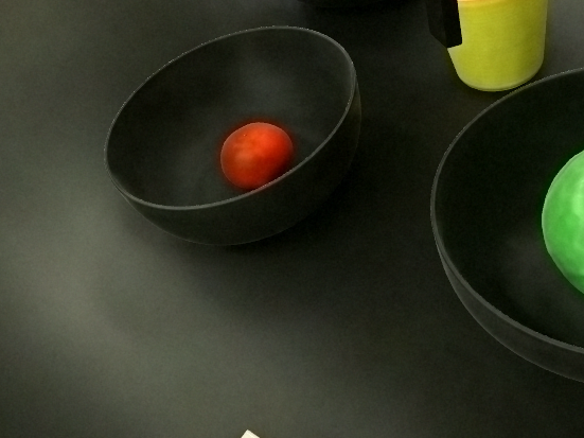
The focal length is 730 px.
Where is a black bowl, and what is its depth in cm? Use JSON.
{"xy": [163, 126], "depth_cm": 52.0}
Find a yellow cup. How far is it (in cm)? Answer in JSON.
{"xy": [495, 19], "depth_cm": 43.2}
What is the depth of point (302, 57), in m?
0.51
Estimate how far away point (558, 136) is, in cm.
39.7
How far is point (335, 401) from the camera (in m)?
0.37
